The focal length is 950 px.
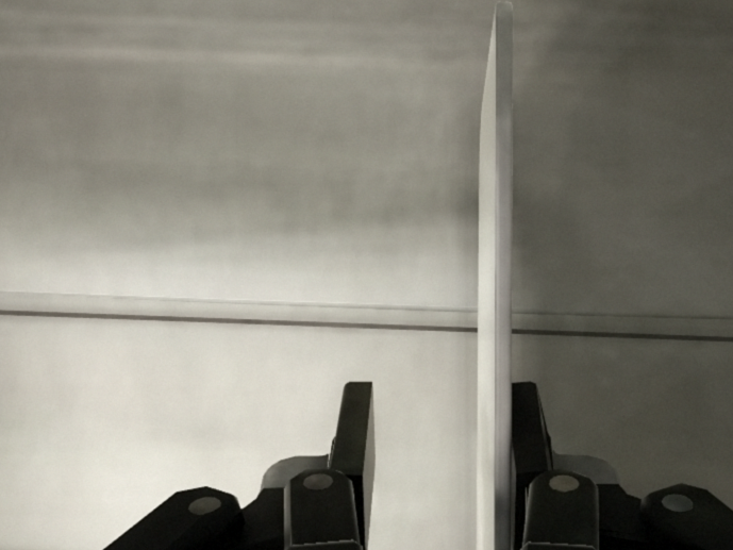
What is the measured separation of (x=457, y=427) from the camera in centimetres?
27.0

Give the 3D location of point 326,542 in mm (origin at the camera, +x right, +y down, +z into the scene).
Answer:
(-6, 42, 148)

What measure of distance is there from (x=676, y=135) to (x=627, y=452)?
9.3 cm

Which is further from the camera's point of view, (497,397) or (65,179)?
(65,179)

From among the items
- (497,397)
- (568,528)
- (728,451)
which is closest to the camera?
(568,528)

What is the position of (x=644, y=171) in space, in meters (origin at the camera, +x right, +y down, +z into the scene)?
(0.080, -0.030, 0.272)

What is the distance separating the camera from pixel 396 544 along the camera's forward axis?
0.268 metres

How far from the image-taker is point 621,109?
274mm

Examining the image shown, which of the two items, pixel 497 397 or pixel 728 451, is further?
pixel 728 451

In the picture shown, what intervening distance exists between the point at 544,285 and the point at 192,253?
0.336 ft

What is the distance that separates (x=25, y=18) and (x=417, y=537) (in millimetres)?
188

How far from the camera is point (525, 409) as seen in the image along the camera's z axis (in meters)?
0.190

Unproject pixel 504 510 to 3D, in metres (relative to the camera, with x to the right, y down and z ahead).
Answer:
(0.026, 0.045, 0.177)

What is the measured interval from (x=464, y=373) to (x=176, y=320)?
3.33 inches

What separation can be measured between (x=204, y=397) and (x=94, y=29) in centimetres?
11.1

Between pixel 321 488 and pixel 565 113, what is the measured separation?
0.156 meters

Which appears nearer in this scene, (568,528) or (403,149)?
(568,528)

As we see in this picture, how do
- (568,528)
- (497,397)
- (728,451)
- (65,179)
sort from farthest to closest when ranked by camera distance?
1. (65,179)
2. (728,451)
3. (497,397)
4. (568,528)

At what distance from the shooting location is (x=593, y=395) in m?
0.268

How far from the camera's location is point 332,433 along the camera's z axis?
0.273 metres

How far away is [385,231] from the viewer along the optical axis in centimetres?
27.6

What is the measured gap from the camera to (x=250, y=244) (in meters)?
0.279

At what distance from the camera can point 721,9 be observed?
0.866 feet
